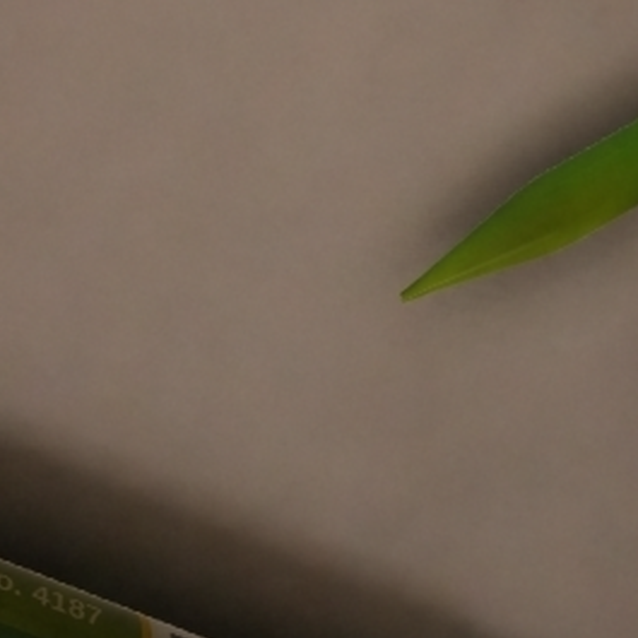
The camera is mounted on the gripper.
Estimate the camera's range to the spot at x=583, y=162. I need it in metres. Just the number.
Answer:
0.172
Camera-to-spot at x=444, y=61 range (metres)? Just the number.
Answer:
0.173
From this vantage point, how far off is the spot at x=458, y=468 (metres)? Just the number.
Answer:
0.182
If you stretched a string from the spot at x=10, y=95 straight to the spot at x=143, y=155, how long would it be (metres)? Just the number.
Answer:
0.014
How far away does the spot at x=10, y=95 sit from the point where this was shot (metres)? Just the number.
Answer:
0.162
